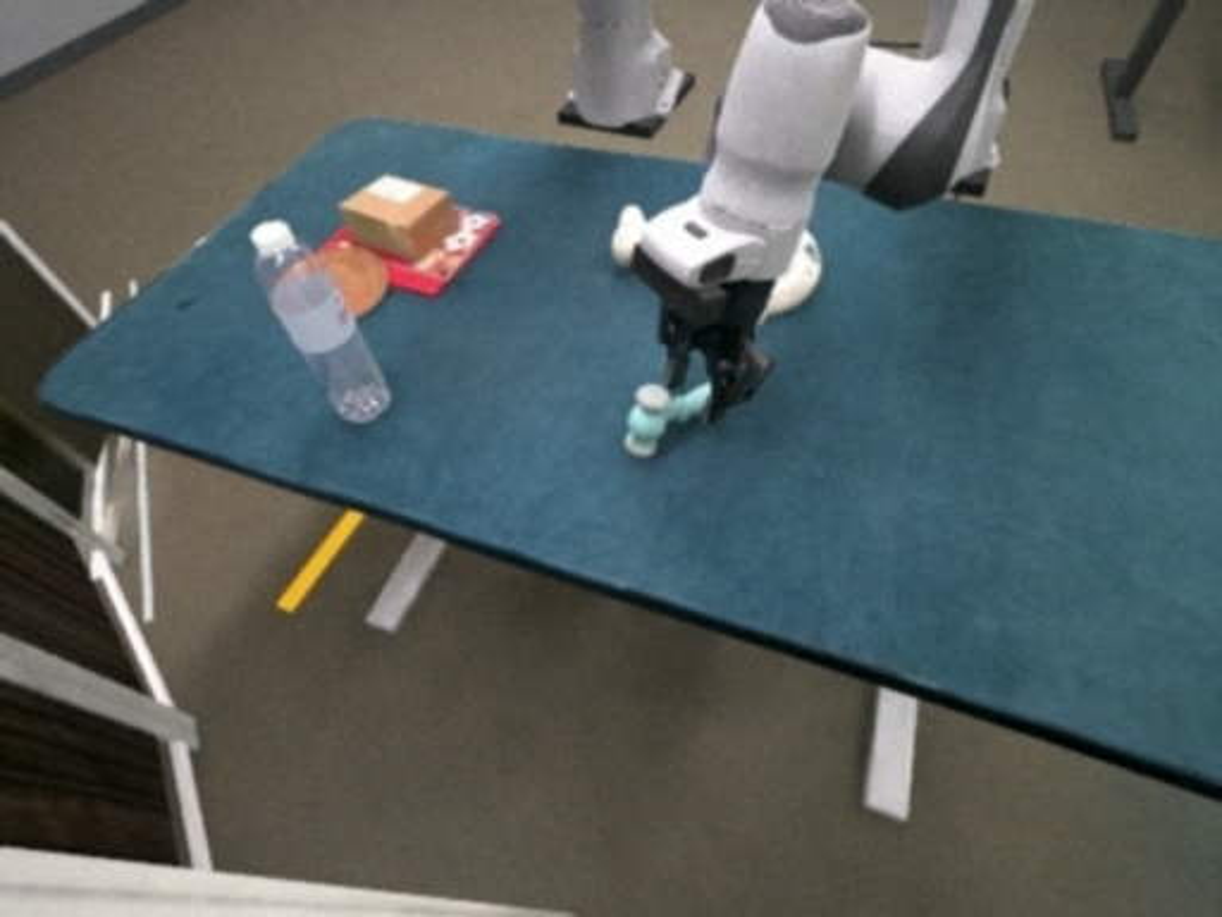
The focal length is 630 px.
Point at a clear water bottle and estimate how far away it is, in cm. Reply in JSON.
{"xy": [340, 357], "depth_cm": 62.7}
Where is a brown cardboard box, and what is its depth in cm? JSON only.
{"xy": [392, 225], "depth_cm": 81.9}
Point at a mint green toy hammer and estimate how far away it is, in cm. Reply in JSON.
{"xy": [655, 411], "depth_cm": 60.0}
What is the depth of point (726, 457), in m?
0.647
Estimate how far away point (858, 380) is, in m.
0.697
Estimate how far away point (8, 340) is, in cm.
129.3
